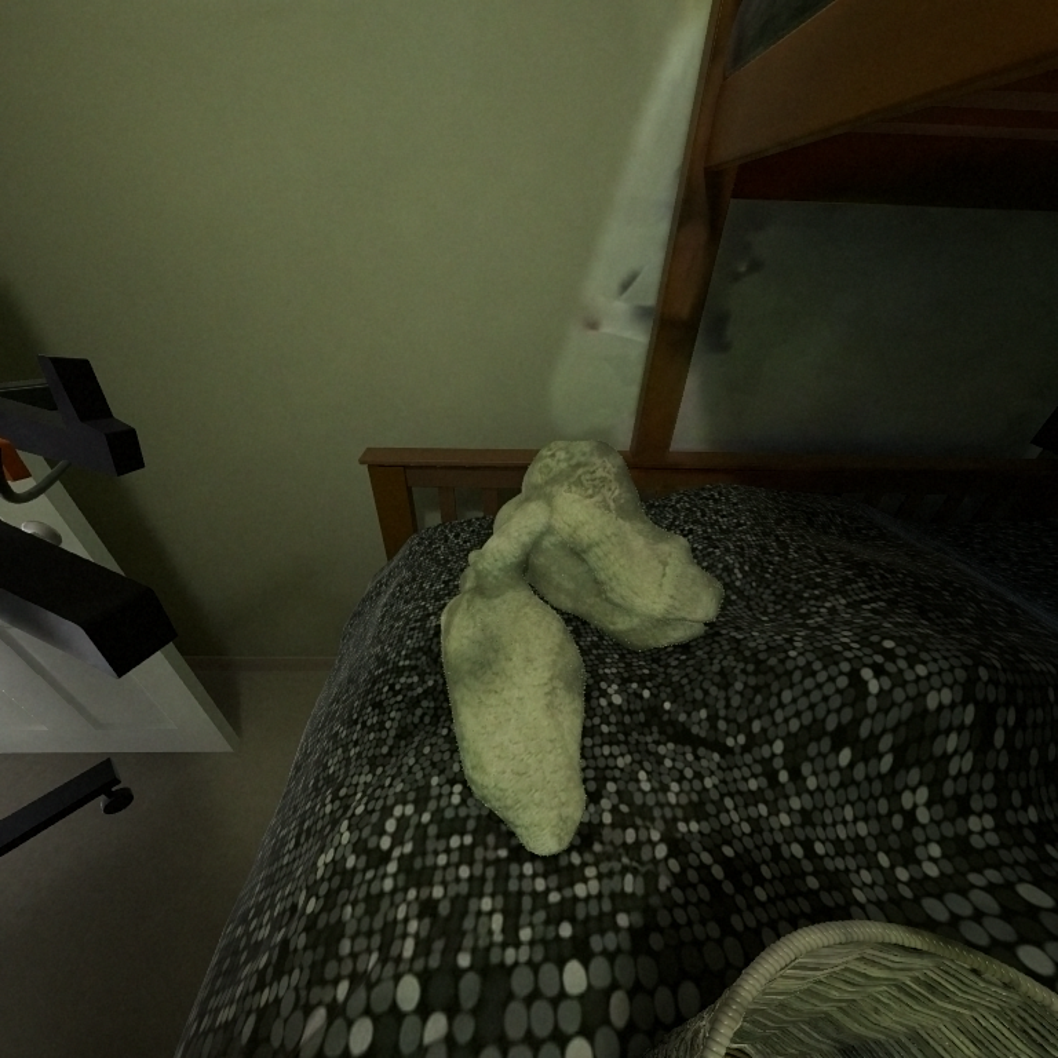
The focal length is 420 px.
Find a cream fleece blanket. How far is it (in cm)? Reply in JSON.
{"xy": [506, 734], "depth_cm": 49.5}
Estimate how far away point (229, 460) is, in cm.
105.3
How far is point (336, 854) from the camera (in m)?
0.473
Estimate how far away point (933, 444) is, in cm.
106.5
